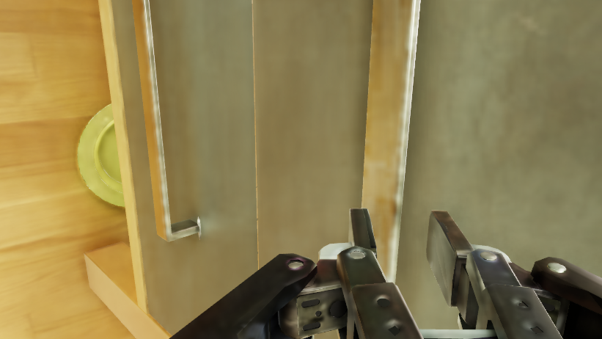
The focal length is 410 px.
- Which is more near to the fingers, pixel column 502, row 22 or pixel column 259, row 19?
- Pixel column 502, row 22.
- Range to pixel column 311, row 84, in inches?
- 9.2 inches.
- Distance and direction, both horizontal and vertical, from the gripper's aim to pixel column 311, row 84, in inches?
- Left: 1.5 inches, up: 2.0 inches.
